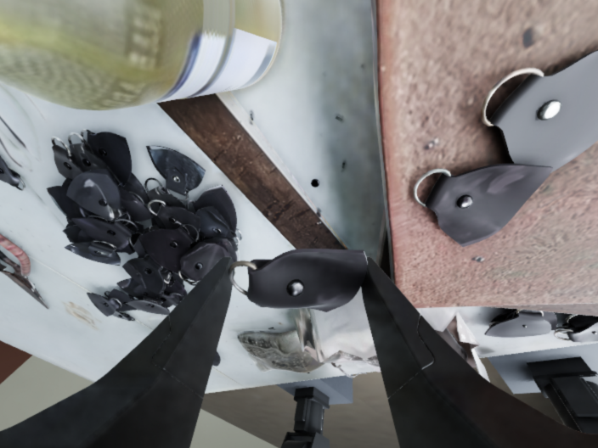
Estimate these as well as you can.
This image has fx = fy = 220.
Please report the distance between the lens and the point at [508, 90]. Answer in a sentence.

The point at [508, 90] appears at a camera distance of 102 mm.

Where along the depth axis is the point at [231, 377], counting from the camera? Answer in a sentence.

Along the camera's viewing axis, the point at [231, 377] is 581 mm out.

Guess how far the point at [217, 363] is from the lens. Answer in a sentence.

By my estimate, the point at [217, 363] is 508 mm from the camera.

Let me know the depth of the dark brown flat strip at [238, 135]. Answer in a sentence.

The dark brown flat strip at [238, 135] is at a depth of 198 mm.

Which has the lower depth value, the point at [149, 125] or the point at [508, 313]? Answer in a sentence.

Measured from the camera, the closer of the point at [149, 125] and the point at [508, 313] is the point at [149, 125].

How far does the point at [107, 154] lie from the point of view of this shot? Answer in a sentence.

From the lens, the point at [107, 154] is about 235 mm away.

